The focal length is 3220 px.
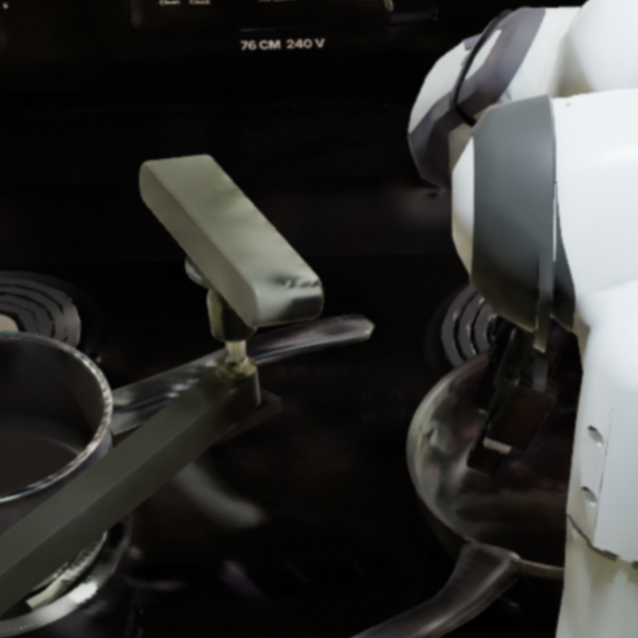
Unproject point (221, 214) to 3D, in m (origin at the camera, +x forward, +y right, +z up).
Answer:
(1.894, -0.057, 0.062)

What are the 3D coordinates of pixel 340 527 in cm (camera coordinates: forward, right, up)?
(226.9, 1.5, -14.8)

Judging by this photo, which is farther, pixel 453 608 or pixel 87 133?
pixel 87 133

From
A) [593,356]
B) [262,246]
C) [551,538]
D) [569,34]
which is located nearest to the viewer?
[593,356]

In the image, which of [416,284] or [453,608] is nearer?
[453,608]

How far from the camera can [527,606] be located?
2154mm

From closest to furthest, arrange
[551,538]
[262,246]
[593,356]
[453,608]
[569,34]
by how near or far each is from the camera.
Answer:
[593,356] → [569,34] → [262,246] → [453,608] → [551,538]

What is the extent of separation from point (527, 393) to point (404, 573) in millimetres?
230

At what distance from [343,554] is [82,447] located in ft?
0.707

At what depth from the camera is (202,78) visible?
2522mm

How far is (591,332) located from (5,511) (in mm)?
768

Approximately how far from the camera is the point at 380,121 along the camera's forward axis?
2.544 metres

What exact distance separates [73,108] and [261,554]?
474 mm

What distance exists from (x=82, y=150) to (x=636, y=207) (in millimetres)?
1143

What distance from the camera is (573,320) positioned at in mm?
1503

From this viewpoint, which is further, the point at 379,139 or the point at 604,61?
the point at 379,139

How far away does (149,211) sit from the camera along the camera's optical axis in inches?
101.03

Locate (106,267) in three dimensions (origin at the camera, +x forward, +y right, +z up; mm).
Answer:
(2542, -168, 41)

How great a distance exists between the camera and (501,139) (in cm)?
150.2

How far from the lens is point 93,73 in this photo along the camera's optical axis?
2519 millimetres

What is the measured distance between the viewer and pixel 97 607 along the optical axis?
7.280 ft

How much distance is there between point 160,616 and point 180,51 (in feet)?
1.655

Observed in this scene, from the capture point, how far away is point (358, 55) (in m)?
2.492
